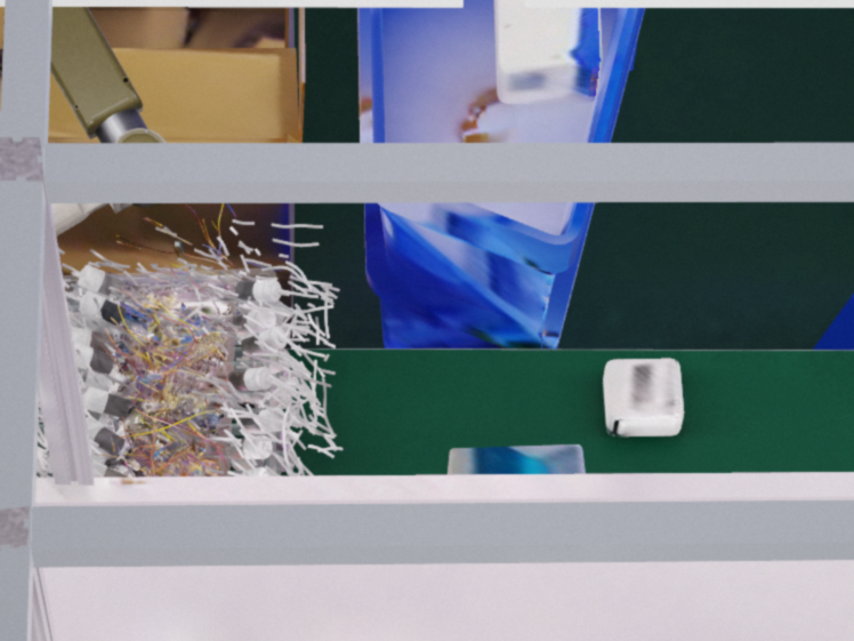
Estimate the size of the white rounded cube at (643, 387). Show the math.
Real span ~ 9.5 cm
Endpoints: (643, 358), (643, 436)
Span in the image = 436 - 358 = 78 px
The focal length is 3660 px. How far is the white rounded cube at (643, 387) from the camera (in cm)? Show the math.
Depth = focal length * real span / span in the image = 3660 * 9.5 / 78 = 445.8 cm
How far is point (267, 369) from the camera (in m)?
4.34
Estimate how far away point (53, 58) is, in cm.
418.5
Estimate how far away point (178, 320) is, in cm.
438.3
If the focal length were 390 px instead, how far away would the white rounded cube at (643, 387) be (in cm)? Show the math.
Depth = focal length * real span / span in the image = 390 * 9.5 / 78 = 47.5 cm
